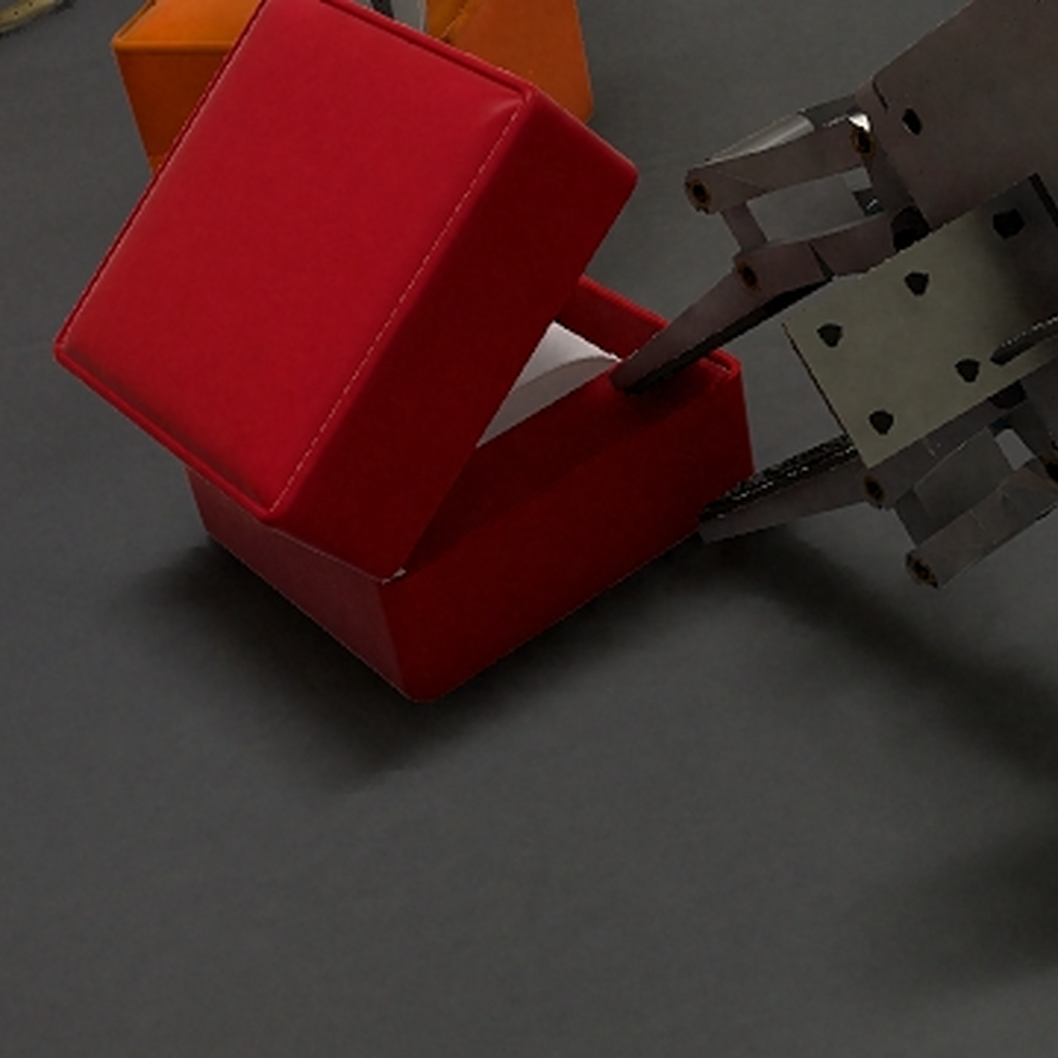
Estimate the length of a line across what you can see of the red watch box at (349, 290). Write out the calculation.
Actual size ≈ 14.2 cm
Opposite edges: (173, 145), (664, 549)
Size in the image = sqrt((664 - 173)^2 + (549 - 145)^2) = 636 px
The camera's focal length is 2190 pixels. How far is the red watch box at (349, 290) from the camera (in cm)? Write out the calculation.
Distance from the camera = focal length * actual size / size in the image = 2190 * 14.2 / 636 = 48.9 cm
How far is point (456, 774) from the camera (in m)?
0.466
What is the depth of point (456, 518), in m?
0.477
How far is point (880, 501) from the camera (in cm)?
42.4
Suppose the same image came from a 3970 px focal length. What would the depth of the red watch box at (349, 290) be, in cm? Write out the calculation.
Distance from the camera = focal length * actual size / size in the image = 3970 * 14.2 / 636 = 88.6 cm
